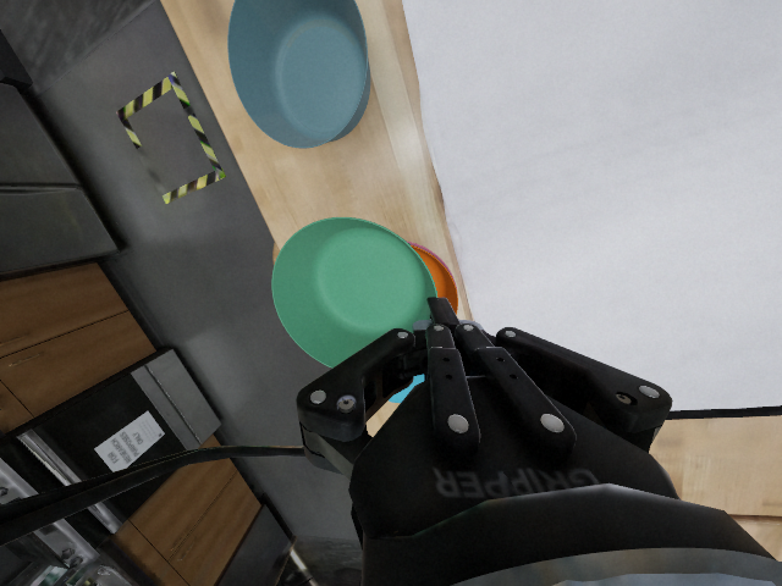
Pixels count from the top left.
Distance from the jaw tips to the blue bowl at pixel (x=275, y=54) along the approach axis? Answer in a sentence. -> The forward distance from the fingertips along the gripper's pointing direction to the blue bowl at pixel (x=275, y=54) is 15.6 cm.
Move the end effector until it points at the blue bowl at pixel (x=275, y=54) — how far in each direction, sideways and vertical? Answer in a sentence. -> You point straight at the blue bowl at pixel (x=275, y=54) after moving 13.5 cm to the left and 19.0 cm up.
